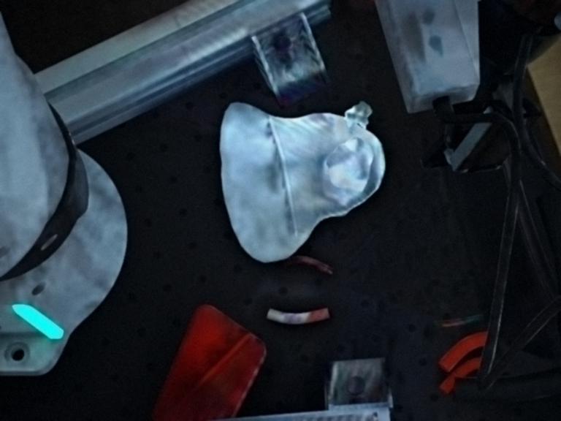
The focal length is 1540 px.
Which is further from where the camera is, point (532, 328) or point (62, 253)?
point (62, 253)

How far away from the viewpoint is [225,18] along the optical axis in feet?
3.58

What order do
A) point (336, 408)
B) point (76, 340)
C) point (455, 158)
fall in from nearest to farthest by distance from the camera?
1. point (455, 158)
2. point (336, 408)
3. point (76, 340)

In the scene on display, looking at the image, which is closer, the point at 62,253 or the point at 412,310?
the point at 62,253

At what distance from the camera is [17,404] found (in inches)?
41.21

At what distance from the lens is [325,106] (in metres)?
1.11

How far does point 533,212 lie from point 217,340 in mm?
239

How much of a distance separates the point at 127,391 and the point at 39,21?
39.70 inches

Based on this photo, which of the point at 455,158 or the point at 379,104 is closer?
the point at 455,158

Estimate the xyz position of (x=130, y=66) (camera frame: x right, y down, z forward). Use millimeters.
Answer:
(-105, -101, 1083)

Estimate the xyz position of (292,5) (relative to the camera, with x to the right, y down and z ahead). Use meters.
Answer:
(0.008, -0.143, 1.079)

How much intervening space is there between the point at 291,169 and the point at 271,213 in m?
0.03

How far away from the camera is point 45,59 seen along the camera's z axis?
194.9 centimetres

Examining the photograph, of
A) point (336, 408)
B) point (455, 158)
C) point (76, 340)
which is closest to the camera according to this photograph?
point (455, 158)

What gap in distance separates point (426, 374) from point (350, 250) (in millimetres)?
101

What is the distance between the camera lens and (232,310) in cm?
106.2

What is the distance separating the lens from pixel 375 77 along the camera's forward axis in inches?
43.79

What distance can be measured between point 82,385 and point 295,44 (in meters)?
0.29

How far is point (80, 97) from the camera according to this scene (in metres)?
1.06

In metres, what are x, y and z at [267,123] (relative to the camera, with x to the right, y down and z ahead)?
(-0.009, -0.061, 1.088)

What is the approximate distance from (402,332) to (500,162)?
18.0cm

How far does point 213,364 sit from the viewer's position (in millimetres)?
1031

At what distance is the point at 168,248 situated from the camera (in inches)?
42.42
